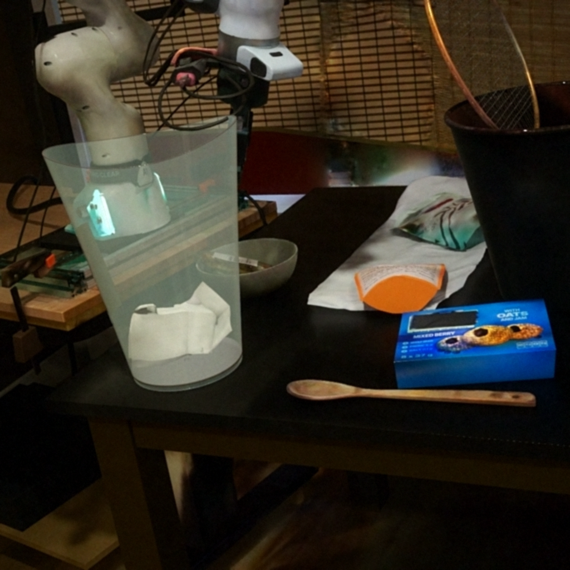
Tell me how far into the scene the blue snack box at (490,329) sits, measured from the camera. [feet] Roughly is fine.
4
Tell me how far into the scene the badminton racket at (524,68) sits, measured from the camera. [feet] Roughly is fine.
5
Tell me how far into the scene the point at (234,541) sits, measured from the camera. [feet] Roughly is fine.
7
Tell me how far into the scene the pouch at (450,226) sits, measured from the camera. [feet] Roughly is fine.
6
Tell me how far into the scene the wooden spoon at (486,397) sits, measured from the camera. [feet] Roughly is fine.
4
